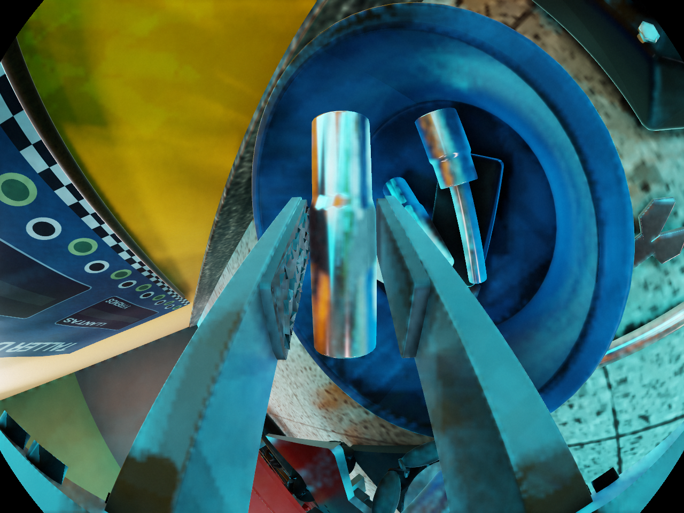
Depth reading at the metal cylinder near (339,228) in inches?
3.2
From this vantage point, how far off is the point at (386,135) in inches?
7.8
Let me know the depth of the big spanner near (648,245). Answer in inches.
3.2
So how far away from us is the socket near (441,125) in this picture in inches?
4.9
What depth would a depth sensor at the camera report for the point at (483,197) in inches?
5.7
